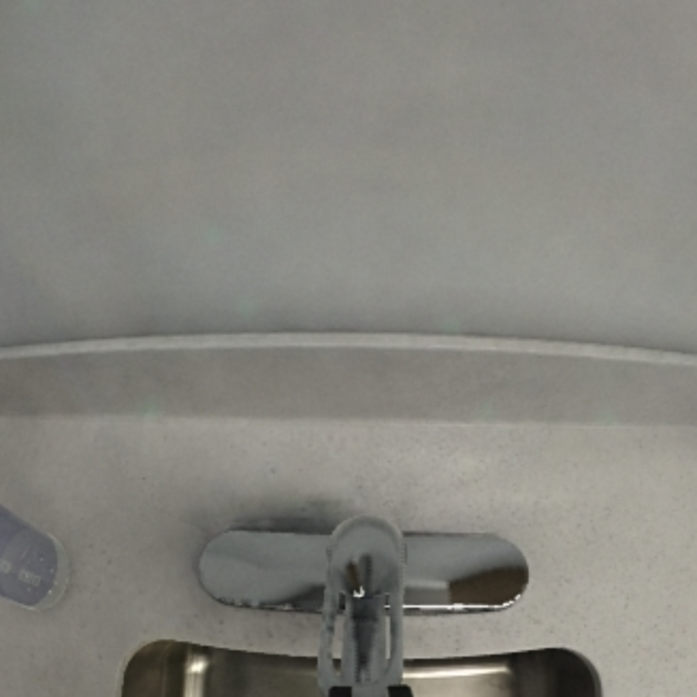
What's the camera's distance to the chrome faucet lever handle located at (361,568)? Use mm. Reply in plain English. The estimated depth of the chrome faucet lever handle located at (361,568) from the camera is 194 mm.
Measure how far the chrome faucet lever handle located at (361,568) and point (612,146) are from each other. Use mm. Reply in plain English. The direct distance between the chrome faucet lever handle located at (361,568) and point (612,146) works out to 263 mm.
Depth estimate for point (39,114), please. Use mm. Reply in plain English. The depth of point (39,114) is 173 mm.
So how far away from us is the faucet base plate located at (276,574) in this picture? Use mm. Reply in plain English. The faucet base plate located at (276,574) appears at a camera distance of 270 mm.
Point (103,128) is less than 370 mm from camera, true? Yes.
